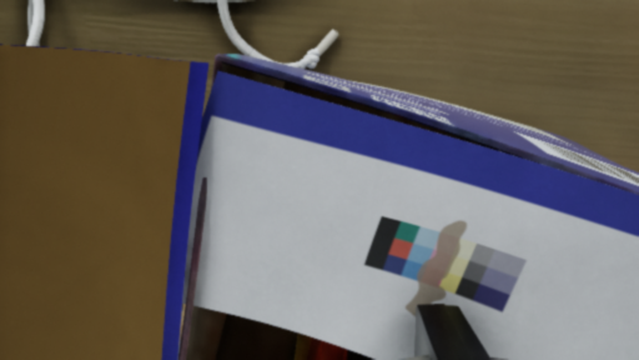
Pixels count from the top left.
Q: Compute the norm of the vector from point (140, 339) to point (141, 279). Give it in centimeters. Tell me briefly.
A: Taking depth into account, point (140, 339) and point (141, 279) are 1.7 cm apart.
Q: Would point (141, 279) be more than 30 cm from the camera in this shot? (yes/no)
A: No
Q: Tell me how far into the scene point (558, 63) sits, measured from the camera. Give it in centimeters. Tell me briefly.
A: The estimated depth of point (558, 63) from the camera is 38.7 cm.
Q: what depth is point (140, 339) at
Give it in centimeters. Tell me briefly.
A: Point (140, 339) sits 16.8 cm from the camera.
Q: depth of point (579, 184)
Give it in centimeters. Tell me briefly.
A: The distance from the camera to point (579, 184) is 16.2 cm.
